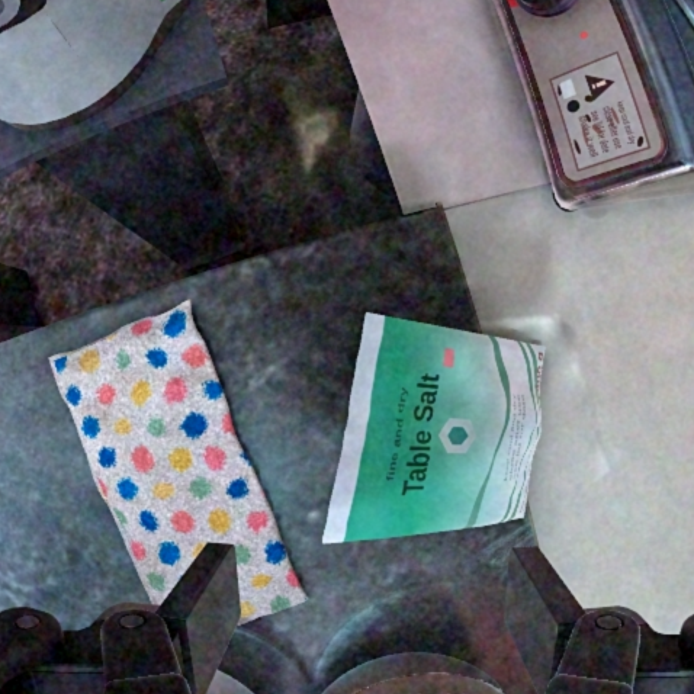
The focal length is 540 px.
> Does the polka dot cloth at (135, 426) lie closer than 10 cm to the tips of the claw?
no
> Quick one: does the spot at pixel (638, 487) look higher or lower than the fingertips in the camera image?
higher
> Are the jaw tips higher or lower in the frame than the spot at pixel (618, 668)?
higher
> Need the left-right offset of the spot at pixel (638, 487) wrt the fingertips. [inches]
right 7.7 in
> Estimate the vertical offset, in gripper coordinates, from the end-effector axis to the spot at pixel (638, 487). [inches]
down 2.2 in
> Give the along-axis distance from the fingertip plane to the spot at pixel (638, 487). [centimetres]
approximately 22.6 cm
